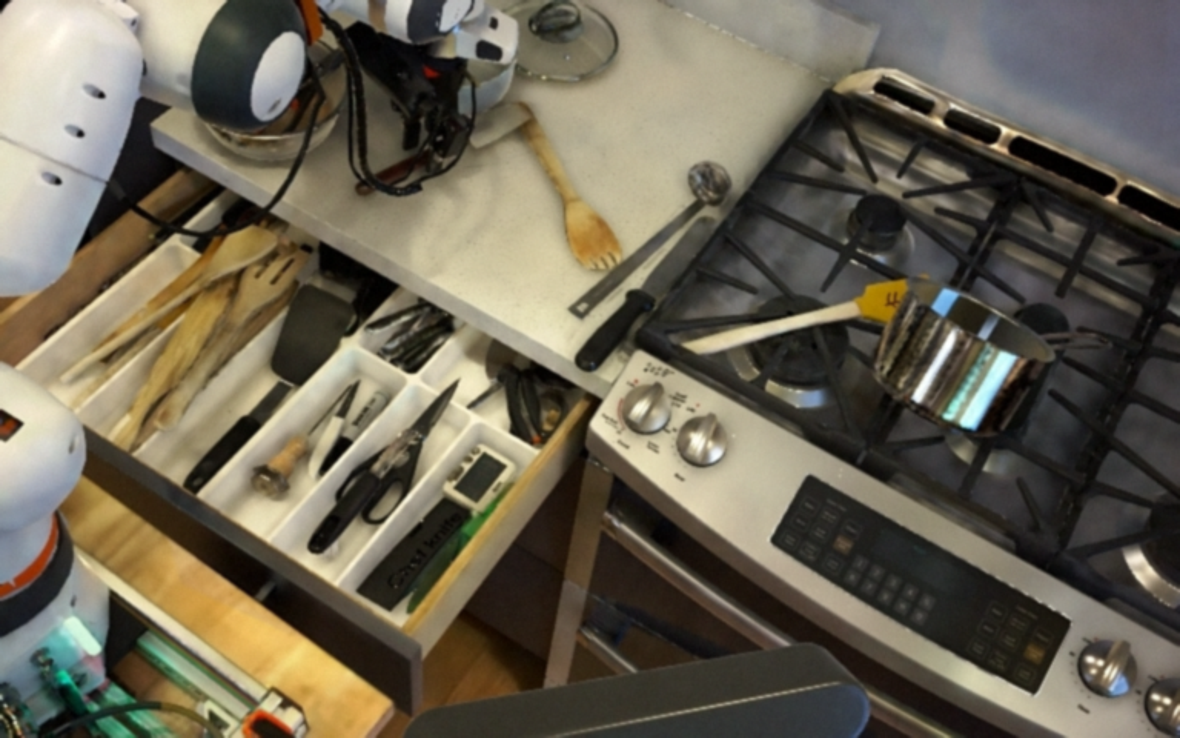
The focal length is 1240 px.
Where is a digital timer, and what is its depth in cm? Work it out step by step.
Pixel: (492, 471)
Endpoints: (461, 464), (497, 495)
Span in pixels = sqrt((497 - 461)^2 + (495 - 464)^2) = 48 px
Real span ≈ 5.8 cm
Depth = focal length * real span / span in pixels = 1240 * 5.8 / 48 = 149.8 cm
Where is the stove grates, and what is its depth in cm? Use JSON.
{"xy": [655, 342], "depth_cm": 136.0}
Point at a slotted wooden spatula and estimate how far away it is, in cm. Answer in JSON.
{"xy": [168, 417], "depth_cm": 139.7}
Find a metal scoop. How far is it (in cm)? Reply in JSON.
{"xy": [712, 186], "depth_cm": 155.7}
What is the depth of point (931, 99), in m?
1.62
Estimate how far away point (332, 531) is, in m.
1.34
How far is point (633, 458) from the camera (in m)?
1.32
